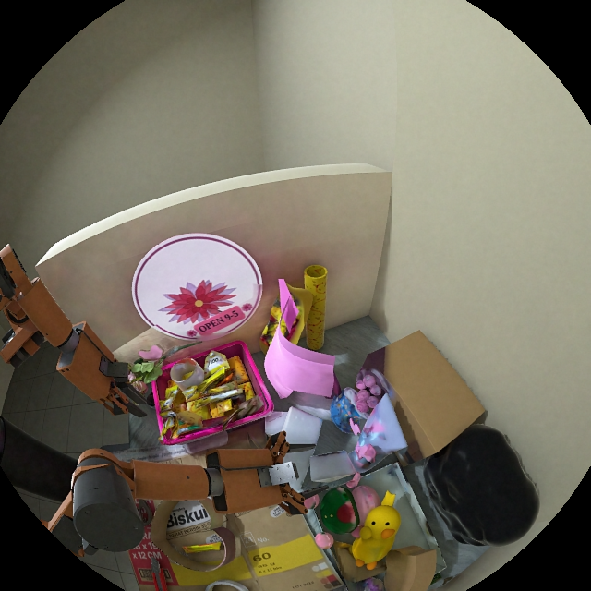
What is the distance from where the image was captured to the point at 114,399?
25.6 centimetres

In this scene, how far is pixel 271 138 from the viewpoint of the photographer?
1.202 m

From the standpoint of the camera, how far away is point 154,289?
427 millimetres

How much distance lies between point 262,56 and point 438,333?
1633 mm

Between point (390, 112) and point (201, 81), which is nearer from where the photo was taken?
point (390, 112)

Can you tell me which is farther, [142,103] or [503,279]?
[142,103]

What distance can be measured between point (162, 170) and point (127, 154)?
0.292m

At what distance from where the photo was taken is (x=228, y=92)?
3.611 ft

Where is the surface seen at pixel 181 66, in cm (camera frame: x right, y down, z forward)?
(-72.9, -146.7, 85.3)

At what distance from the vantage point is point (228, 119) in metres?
1.230

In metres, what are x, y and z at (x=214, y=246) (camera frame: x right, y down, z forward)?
(-0.154, -0.094, 0.424)

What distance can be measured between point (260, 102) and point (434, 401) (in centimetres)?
175.3

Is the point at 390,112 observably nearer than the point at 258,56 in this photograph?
Yes

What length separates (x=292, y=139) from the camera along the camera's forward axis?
0.932 meters

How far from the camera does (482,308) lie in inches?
13.17

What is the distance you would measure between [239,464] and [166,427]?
0.320 m

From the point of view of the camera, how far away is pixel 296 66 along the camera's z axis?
61.9 centimetres
